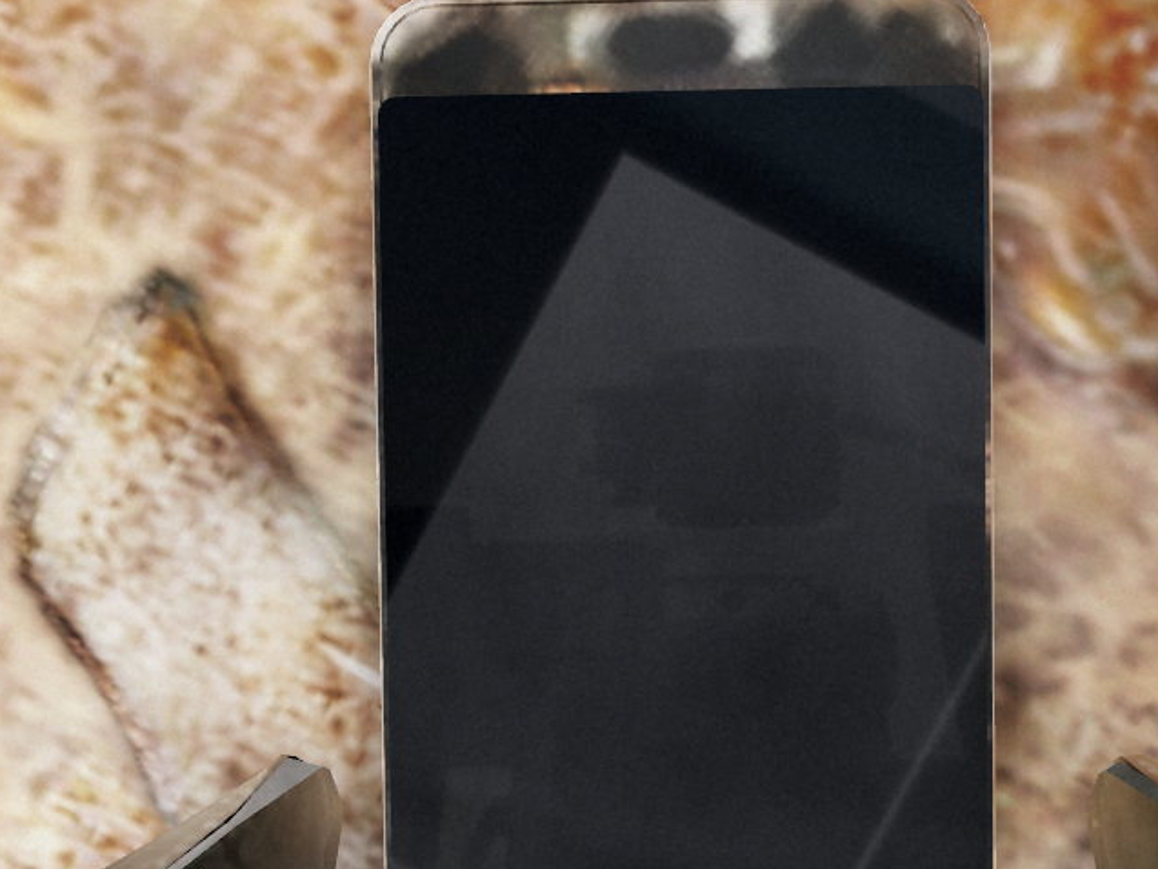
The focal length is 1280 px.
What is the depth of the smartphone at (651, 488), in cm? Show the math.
Physical size ≈ 7.0 cm
Edge pixels: (378, 492), (992, 484)
Size in the image = sqrt((992 - 378)^2 + (492 - 484)^2) = 614 px
Distance from the camera = focal length * physical size / size in the image = 1280 * 7.0 / 614 = 14.6 cm
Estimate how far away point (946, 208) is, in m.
0.145
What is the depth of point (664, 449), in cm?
14.6
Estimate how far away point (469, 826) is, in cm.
14.8
